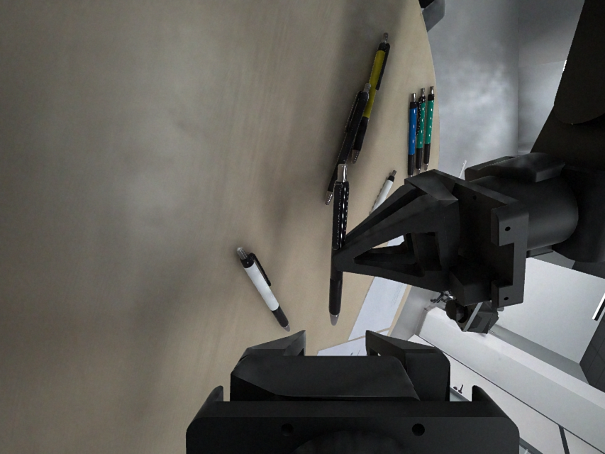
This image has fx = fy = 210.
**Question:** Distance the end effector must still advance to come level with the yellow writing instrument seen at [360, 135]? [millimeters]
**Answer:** 94mm along the approach axis.

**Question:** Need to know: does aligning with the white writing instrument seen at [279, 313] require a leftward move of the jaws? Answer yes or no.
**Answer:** Yes.

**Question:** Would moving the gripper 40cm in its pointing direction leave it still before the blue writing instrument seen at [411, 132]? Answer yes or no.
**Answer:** No.

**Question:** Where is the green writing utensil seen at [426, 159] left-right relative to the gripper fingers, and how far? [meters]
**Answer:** Estimate: 0.188m to the right.

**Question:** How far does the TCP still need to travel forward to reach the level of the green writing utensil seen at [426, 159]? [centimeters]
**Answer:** Still 25.3cm.

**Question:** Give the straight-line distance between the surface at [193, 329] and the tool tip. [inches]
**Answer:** My estimate: 5.0in.

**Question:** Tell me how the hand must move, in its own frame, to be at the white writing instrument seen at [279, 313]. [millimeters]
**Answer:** You'd move 61mm to the left, 13mm down and 76mm forward.

